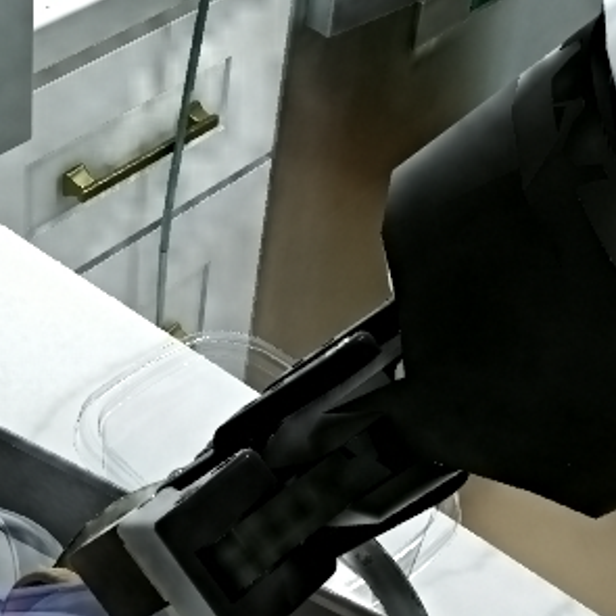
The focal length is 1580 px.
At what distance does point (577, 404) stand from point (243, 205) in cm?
115.8

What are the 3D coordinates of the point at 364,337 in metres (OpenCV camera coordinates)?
(0.010, 0.005, 0.293)

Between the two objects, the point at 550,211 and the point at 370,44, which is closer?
the point at 550,211

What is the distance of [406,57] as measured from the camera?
153.5cm

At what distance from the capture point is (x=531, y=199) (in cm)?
24.7

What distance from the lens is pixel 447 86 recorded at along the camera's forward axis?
64.58 inches

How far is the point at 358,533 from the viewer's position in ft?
1.001

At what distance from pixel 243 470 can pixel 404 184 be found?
57 mm

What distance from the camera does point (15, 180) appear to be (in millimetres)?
1120

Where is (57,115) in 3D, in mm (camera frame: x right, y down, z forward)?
(-178, -137, 1124)

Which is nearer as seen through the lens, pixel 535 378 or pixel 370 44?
pixel 535 378

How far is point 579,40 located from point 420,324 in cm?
5.2

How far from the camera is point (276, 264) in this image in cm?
153.0

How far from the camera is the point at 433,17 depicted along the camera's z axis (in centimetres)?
152.6

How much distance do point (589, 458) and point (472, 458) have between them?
0.062ft

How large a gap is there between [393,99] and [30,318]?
2.644 ft

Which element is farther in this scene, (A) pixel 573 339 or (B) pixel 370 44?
(B) pixel 370 44

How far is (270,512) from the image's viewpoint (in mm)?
269

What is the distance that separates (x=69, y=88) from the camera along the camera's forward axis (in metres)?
1.120

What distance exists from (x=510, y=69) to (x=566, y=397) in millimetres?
1529

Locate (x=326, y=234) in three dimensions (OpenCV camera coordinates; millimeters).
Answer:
(18, -73, 1585)
